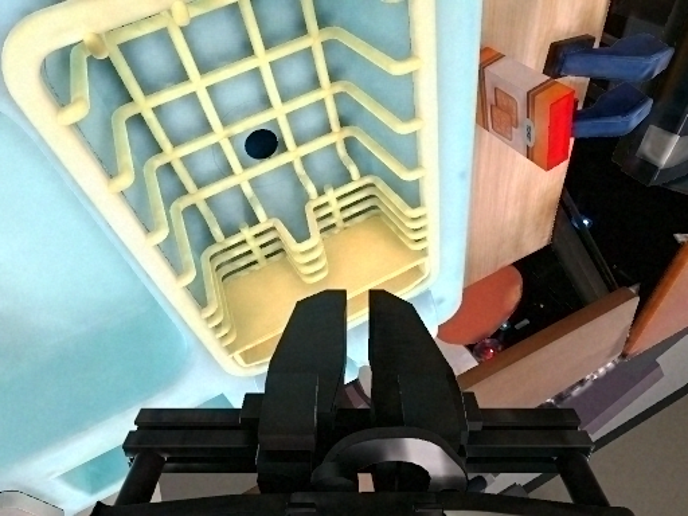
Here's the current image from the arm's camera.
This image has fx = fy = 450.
What distance is point (426, 175) from the camera at? -> Roughly 201 mm.
Is it the blue clamp located at (629, 59) or the yellow dish rack located at (379, 246) that's farther from the camera? -> The blue clamp.
Is point (40, 230) farther from the camera than point (86, 332), or is it the other way around? -> Point (86, 332).
Does point (480, 92) or point (384, 94) sit farther from the camera? -> Point (480, 92).
Tell me if point (286, 175) is nearer to the camera than 110 mm. (Y/N) -> N.
